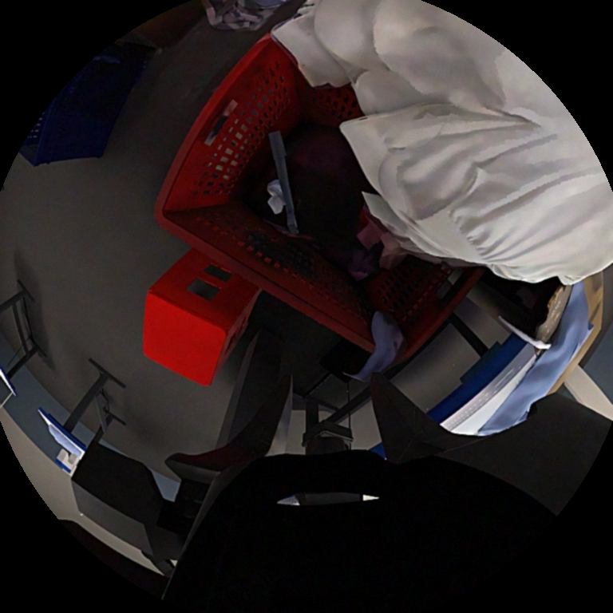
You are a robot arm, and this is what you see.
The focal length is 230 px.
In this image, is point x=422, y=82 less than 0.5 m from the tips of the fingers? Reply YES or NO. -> YES.
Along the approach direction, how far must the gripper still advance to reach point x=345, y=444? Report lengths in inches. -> 3.8 in.
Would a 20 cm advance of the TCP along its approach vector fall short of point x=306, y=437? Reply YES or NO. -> NO.
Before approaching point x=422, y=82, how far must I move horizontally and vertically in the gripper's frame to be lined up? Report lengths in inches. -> 3.4 in to the right, 8.6 in up.
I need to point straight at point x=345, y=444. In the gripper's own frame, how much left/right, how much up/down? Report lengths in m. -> 0.050 m to the right, 0.256 m down.
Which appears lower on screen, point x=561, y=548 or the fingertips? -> Point x=561, y=548.
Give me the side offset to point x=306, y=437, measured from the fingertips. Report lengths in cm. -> 1.5 cm to the left.
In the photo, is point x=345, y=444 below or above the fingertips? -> Below.
